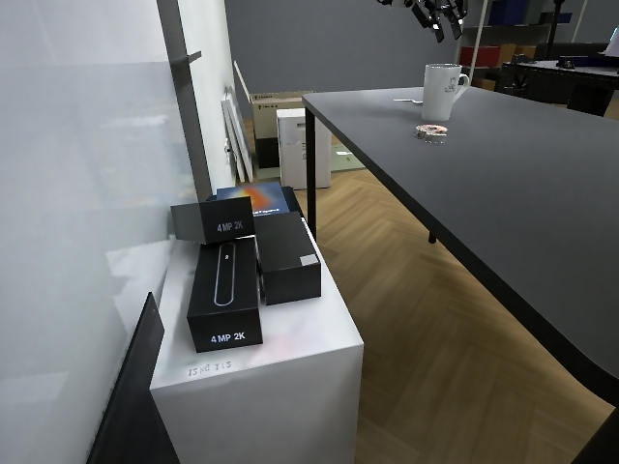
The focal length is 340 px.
### Report the depth value at point x=496, y=231.
(a) 841 millimeters (b) 413 millimeters
b

### Report the depth value at point x=172, y=108.
(a) 1442 millimeters (b) 553 millimeters (c) 893 millimeters
c

### Report the depth value at the white mug located at x=444, y=73.
(a) 254 millimeters (b) 457 millimeters (c) 822 millimeters
c

### Report the depth value at the black box located at x=280, y=278.
(a) 581 millimeters (b) 365 millimeters (c) 144 millimeters (d) 229 millimeters
a

### Report the depth value at the clear tape dispenser located at x=431, y=133.
(a) 731 millimeters (b) 383 millimeters
a

